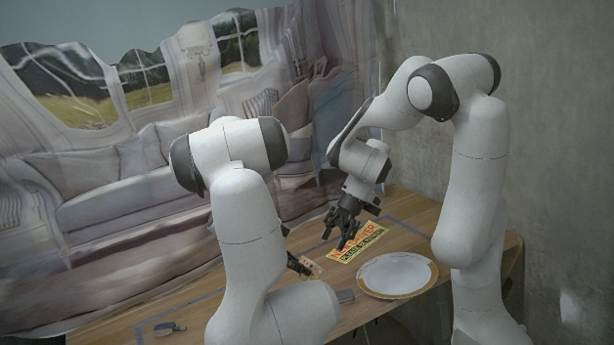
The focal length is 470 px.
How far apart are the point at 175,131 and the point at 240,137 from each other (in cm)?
93.4

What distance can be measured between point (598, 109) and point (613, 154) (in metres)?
0.127

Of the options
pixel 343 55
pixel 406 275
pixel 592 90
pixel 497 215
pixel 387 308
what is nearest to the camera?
pixel 497 215

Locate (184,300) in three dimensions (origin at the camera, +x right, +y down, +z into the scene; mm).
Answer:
(-431, 449, 1659)

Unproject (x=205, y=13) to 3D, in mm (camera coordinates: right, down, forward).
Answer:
(-533, -840, 2493)

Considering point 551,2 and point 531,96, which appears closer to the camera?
point 551,2

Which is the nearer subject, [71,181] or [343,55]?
[71,181]

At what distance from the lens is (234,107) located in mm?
1733

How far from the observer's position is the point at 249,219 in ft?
2.514

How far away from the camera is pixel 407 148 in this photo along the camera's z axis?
2091 mm

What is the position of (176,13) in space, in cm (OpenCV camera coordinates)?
(-66.8, -81.6, 242.3)

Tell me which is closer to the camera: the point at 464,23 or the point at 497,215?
the point at 497,215

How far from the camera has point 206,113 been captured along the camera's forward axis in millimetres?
1725

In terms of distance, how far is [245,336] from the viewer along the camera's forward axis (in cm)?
81.0

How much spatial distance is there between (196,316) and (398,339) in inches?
52.91

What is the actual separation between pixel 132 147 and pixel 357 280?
2.883ft

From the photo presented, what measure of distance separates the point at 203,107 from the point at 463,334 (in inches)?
44.98

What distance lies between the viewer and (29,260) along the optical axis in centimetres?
149.6

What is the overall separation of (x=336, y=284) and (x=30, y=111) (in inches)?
43.86

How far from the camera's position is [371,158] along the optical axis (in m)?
1.275

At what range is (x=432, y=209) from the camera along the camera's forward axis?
6.362ft

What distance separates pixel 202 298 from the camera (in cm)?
164.8

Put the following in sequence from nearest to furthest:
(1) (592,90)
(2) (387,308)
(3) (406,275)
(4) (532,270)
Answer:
(1) (592,90) → (2) (387,308) → (3) (406,275) → (4) (532,270)
